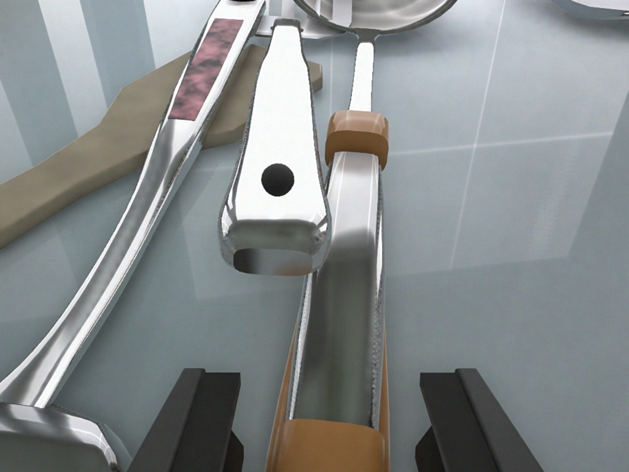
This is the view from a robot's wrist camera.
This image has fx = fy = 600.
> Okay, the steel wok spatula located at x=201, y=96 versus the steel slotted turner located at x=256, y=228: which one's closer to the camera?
the steel slotted turner
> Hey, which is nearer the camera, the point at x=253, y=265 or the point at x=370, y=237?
the point at x=253, y=265
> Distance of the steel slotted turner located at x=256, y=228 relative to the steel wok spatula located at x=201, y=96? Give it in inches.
5.2 inches
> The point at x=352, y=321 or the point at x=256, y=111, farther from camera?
the point at x=256, y=111
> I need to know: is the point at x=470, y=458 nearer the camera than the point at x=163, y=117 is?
yep
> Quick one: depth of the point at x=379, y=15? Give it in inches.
13.7 inches
